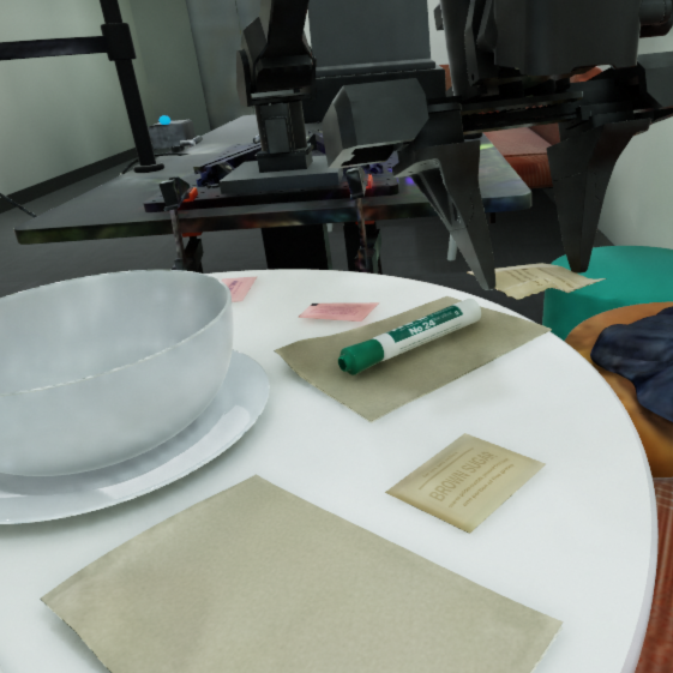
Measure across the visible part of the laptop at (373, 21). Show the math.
Physical size ≈ 30.9 cm
Edges: (309, 27), (428, 17)
Size in the image = sqrt((428 - 309)^2 + (27 - 17)^2) = 119 px
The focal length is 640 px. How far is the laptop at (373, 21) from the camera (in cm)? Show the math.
Depth = focal length * physical size / size in the image = 640 * 30.9 / 119 = 166.2 cm
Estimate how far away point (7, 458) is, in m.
0.296
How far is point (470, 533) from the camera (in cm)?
27.7
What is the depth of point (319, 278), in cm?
60.3
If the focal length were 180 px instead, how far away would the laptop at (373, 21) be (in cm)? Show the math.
Depth = focal length * physical size / size in the image = 180 * 30.9 / 119 = 46.7 cm
